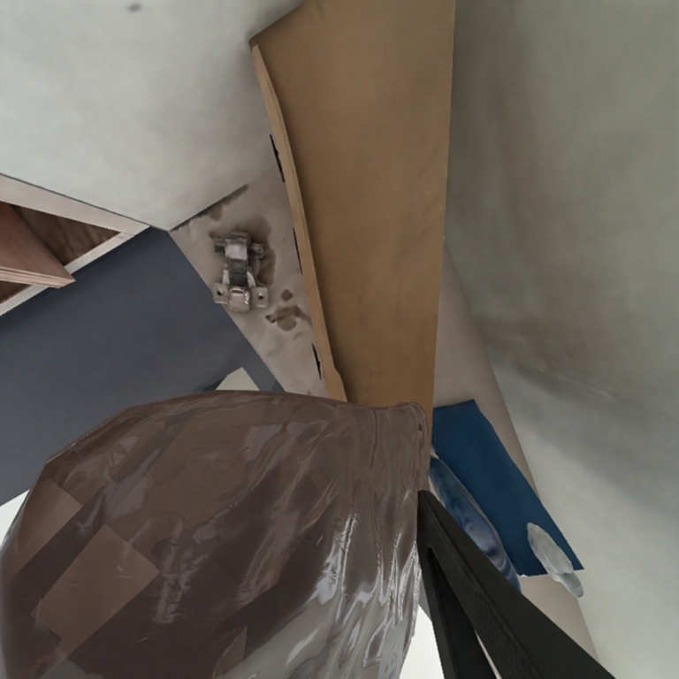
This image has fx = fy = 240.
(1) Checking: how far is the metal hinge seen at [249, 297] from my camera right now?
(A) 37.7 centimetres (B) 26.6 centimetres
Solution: B
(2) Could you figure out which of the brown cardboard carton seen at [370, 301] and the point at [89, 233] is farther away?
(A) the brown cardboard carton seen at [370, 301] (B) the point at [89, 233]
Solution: B
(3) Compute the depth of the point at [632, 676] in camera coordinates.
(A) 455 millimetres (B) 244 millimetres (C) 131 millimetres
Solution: A
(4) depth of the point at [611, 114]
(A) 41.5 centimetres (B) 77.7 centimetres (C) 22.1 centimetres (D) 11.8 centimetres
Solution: D
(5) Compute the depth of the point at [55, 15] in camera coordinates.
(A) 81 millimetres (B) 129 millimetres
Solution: A
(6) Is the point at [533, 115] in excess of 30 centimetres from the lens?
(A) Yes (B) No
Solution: B
